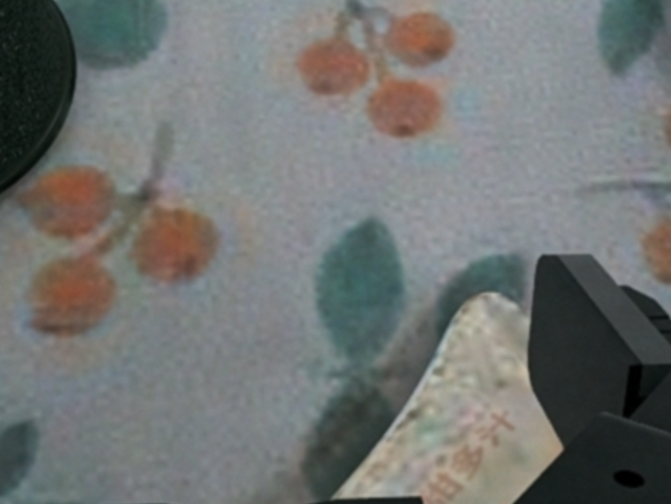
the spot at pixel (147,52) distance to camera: 0.276 m
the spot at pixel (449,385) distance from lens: 0.227 m
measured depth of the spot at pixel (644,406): 0.104 m
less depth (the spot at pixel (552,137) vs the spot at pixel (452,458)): the spot at pixel (452,458)
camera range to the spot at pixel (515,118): 0.277 m
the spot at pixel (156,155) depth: 0.264 m
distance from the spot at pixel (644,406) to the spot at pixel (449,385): 0.125 m
